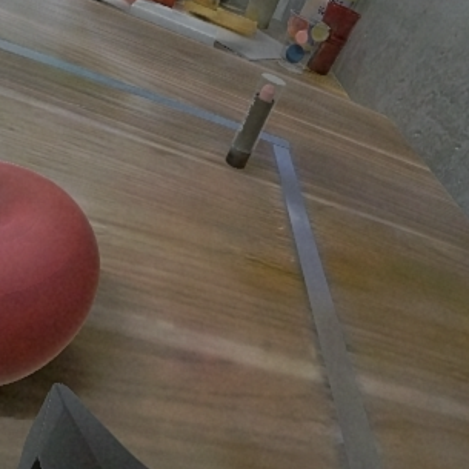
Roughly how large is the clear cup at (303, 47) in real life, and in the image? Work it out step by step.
Physical size ≈ 11.9 cm
Edge pixels: (297, 73), (311, 17)
Size in pixels = √((311 - 297)² + (73 - 17)²) = 58 px
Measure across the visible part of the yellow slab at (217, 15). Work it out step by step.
Physical size ≈ 19.0 cm
Edge pixels: (183, 4), (256, 29)
Size in pixels = √((256 - 183)² + (29 - 4)²) = 77 px
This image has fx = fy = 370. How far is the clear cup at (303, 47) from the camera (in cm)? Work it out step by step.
Distance from the camera = focal length × physical size / size in pixels = 370 × 11.9 / 58 = 75.9 cm
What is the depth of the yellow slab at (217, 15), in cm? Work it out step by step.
Distance from the camera = focal length × physical size / size in pixels = 370 × 19.0 / 77 = 91.3 cm
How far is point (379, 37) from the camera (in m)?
0.78
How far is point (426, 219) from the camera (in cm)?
37.8
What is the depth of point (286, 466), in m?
0.16
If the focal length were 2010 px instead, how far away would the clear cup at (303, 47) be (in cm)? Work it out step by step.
Distance from the camera = focal length × physical size / size in pixels = 2010 × 11.9 / 58 = 412.4 cm
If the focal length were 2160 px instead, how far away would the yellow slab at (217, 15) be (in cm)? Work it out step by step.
Distance from the camera = focal length × physical size / size in pixels = 2160 × 19.0 / 77 = 533.0 cm
